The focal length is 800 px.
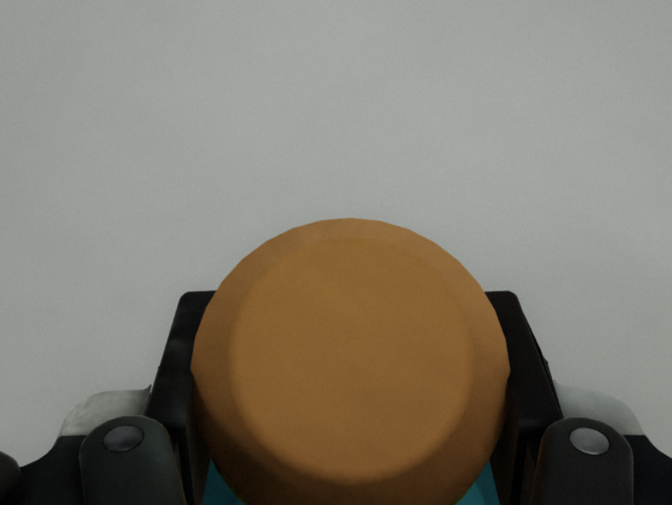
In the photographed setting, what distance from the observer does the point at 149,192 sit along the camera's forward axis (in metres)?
0.23

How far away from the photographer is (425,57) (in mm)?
241

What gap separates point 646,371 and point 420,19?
0.12 meters

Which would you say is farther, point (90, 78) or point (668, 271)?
point (90, 78)

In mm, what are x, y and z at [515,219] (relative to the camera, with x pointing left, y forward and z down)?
(-50, 224, -9)

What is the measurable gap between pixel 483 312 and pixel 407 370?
1.9cm

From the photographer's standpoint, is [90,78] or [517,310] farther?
[90,78]

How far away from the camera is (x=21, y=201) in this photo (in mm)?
229

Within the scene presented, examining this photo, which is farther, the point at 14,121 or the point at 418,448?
the point at 14,121

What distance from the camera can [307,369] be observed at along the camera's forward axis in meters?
0.11

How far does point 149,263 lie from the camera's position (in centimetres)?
22.2

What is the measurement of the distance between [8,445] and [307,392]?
0.13 meters

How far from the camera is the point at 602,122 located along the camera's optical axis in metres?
0.23

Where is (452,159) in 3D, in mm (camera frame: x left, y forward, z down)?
(-34, 230, -27)

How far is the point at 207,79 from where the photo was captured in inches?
9.47

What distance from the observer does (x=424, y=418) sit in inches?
4.28
